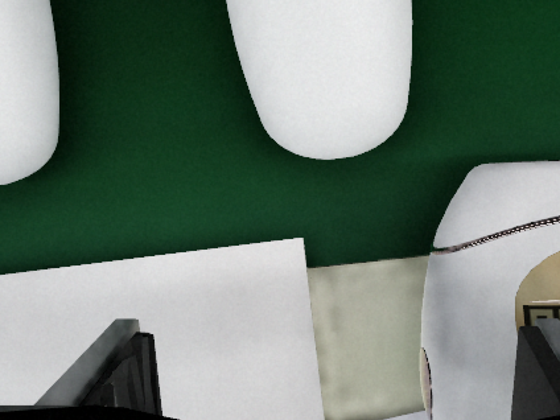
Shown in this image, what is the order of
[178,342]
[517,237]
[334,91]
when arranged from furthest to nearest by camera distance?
[178,342] > [334,91] > [517,237]

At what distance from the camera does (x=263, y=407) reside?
6.98 inches

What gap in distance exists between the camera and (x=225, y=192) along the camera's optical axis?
0.186m

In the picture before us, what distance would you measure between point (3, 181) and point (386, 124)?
0.335 feet

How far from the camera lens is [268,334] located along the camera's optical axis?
17.8 centimetres

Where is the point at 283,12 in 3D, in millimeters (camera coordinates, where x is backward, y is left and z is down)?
(-148, -1, -46)

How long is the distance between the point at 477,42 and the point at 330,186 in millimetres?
60

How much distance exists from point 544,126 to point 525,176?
5.1cm

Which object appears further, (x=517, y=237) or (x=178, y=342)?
(x=178, y=342)

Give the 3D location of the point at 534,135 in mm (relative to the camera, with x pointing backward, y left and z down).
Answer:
(-175, -74, -22)

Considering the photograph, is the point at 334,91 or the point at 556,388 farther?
the point at 334,91

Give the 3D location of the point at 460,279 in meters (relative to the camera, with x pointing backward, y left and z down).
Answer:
(-0.132, -0.039, 0.015)

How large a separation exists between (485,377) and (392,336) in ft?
0.173

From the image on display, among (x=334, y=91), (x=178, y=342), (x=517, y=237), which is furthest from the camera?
(x=178, y=342)

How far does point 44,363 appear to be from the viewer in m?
0.187

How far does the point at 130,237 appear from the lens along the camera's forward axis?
0.621 feet

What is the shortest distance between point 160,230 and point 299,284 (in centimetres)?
4.4

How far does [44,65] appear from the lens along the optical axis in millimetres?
170

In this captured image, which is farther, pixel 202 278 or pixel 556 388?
pixel 202 278

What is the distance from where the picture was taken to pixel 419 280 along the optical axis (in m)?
0.176

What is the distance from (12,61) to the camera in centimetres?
16.3

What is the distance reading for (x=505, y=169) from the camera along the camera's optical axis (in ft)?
0.448

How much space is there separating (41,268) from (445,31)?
137mm
